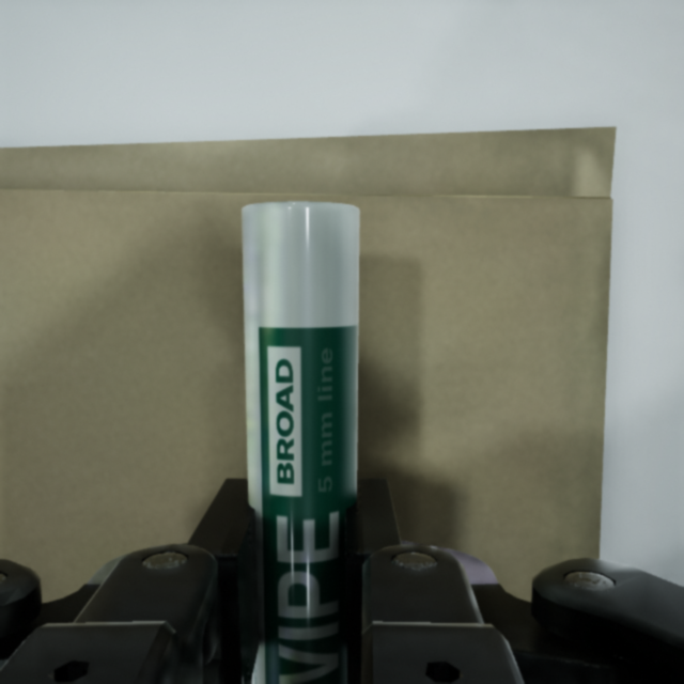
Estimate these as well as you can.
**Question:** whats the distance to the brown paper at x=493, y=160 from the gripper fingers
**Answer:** Approximately 90 millimeters

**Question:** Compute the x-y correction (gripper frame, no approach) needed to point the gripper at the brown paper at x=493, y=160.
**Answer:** 40 millimeters to the right, then 73 millimeters up

